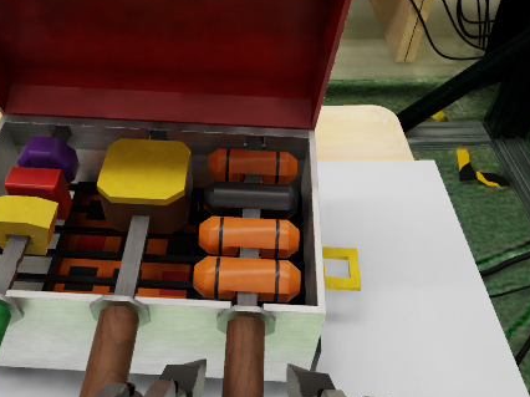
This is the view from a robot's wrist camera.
Question: I need the distance between the fingertips and the dark sausage at (278,197). Use inches. Tell me briefly.
Answer: Approximately 4.1 in.

Question: How far ahead along the tool axis is the skewer at (244,319) from the TCP? Use inches. Tell me briefly.
Answer: Around 0.8 in to go.

Question: If I want the fingers aimed exactly at the skewer at (244,319), how do I shift them without going forward? Use inches. Tell me briefly.
Answer: It needs 0.0 in to the left and 0.7 in up.

Question: Can you tell how far the sausage at (218,232) is from the camera? Use inches. Tell me briefly.
Answer: 11.1 in.

Question: Where is the yellow block at (20,214) vertically relative to where my hand is pointing, in the wrist camera image? Use inches. Tell me briefly.
Answer: Shift 2.6 in up to line up.

